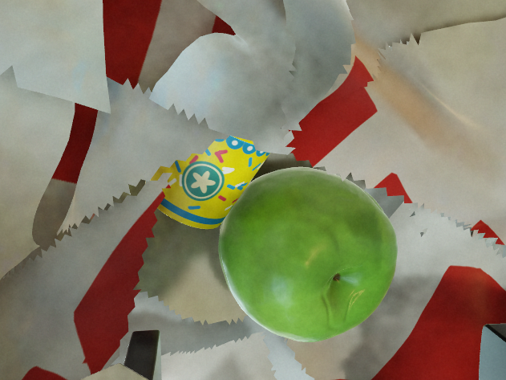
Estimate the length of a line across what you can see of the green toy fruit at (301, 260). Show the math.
Actual span ≈ 7.3 cm
Opposite edges: (258, 324), (355, 184)
Apparent span = √((355 − 258)² + (324 − 184)²) = 170 px
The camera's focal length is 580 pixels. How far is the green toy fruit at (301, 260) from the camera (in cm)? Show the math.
Distance from the camera = focal length × actual span / apparent span = 580 × 7.3 / 170 = 24.9 cm
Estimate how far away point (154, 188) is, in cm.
18.9
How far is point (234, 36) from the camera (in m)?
0.129
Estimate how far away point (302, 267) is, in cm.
22.7
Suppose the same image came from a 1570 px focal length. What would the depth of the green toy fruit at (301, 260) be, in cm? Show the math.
Distance from the camera = focal length × actual span / apparent span = 1570 × 7.3 / 170 = 67.4 cm
